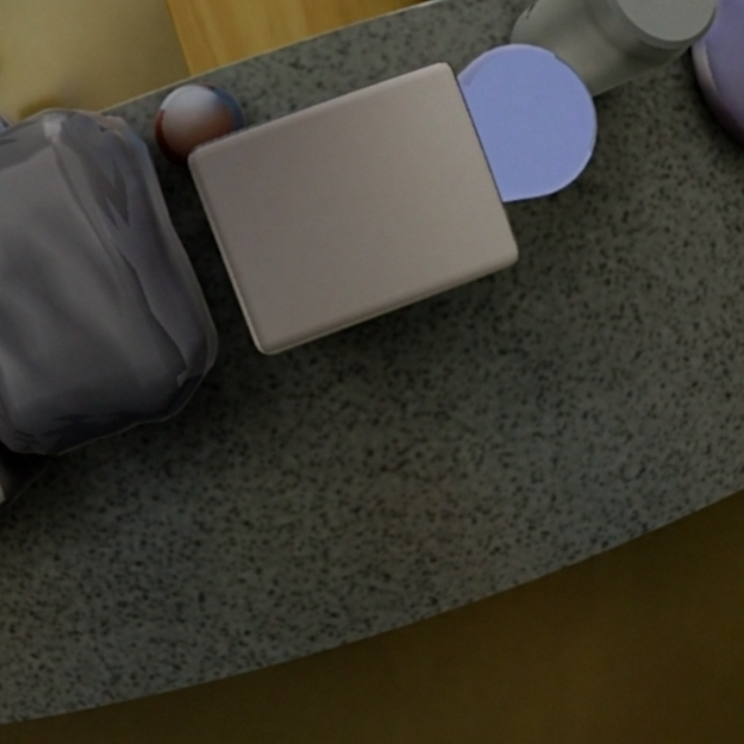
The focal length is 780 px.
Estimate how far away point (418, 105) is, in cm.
36.6
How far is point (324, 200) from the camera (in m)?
0.370
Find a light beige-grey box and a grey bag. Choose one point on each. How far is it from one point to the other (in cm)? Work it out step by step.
Light beige-grey box: at (374, 170), depth ≈ 36.9 cm
Grey bag: at (58, 332), depth ≈ 42.9 cm
Difference across the image ≈ 19.0 cm
Depth difference = 42.9 − 36.9 = 6.0 cm
Total distance = √(difference across the image² + depth difference²) = √(19.0² + 6.0²) = 19.9 cm
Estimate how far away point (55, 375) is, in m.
0.429
